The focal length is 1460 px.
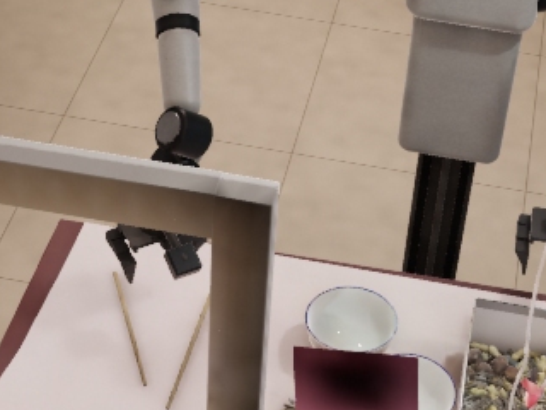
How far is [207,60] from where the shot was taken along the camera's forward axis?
13.163ft

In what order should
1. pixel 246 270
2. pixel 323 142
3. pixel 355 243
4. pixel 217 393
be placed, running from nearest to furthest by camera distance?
pixel 246 270, pixel 217 393, pixel 355 243, pixel 323 142

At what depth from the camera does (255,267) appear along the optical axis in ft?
4.93

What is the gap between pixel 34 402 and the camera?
2107 mm

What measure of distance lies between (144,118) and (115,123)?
77 millimetres

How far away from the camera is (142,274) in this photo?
230.7 cm

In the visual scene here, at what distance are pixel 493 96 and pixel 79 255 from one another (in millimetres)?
701

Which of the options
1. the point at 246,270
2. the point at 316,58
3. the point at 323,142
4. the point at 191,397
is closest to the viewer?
the point at 246,270

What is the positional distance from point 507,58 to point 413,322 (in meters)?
0.43

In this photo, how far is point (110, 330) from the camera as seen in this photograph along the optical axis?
87.23 inches

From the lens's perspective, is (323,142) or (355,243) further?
(323,142)

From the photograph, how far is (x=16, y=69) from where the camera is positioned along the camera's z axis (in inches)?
155.25

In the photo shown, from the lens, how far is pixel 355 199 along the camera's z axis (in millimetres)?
3613

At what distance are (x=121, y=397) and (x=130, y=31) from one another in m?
2.12

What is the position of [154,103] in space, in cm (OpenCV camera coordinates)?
(-31.1, -26.7, 386.1)

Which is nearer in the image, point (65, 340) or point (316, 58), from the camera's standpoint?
point (65, 340)

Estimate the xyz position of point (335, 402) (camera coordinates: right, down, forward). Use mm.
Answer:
(71, 223, 1664)

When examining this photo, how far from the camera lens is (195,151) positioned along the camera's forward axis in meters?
2.04

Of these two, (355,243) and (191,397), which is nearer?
(191,397)

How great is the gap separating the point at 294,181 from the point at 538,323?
5.114 feet

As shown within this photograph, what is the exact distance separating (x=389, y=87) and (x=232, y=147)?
0.50 metres

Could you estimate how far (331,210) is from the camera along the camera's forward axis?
3576 millimetres

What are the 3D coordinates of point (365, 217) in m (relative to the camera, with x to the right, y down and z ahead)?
(0.227, 0.031, 3.563)
